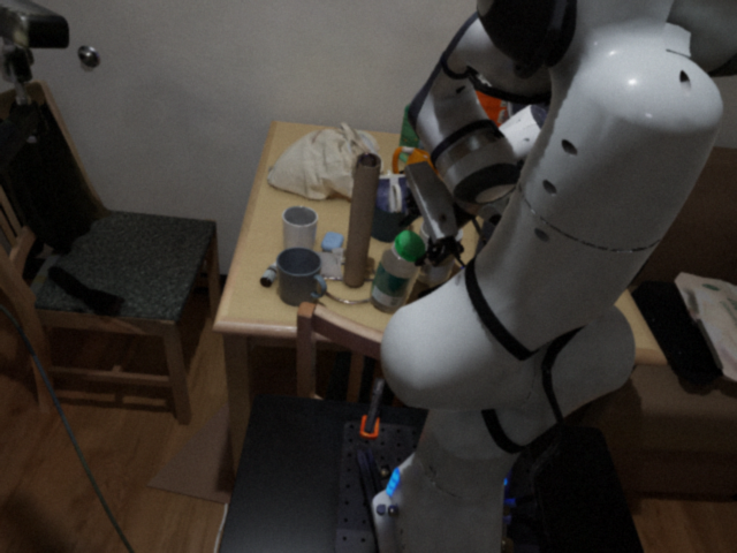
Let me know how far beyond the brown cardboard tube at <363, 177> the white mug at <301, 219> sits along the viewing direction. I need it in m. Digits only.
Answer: 0.248
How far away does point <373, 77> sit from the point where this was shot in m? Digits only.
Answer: 1.647
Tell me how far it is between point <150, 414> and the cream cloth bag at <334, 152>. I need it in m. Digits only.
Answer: 1.042
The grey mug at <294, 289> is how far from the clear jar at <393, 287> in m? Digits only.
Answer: 0.191
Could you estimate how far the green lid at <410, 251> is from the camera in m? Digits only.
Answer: 1.010
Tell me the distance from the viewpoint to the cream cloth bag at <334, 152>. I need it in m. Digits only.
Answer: 1.359
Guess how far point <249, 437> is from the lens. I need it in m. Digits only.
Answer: 0.861
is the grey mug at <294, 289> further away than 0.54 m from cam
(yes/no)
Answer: yes
